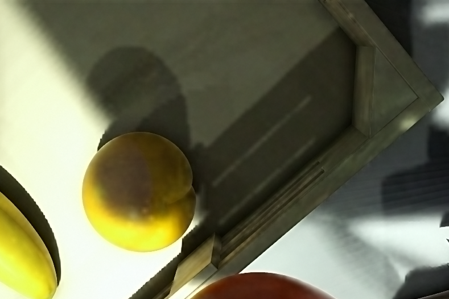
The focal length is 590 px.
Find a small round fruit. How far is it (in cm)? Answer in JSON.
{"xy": [119, 182], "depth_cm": 27.9}
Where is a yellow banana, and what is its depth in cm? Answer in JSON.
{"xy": [17, 258], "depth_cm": 31.3}
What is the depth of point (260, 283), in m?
0.17
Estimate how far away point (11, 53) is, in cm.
31.3
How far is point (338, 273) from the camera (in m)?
0.35
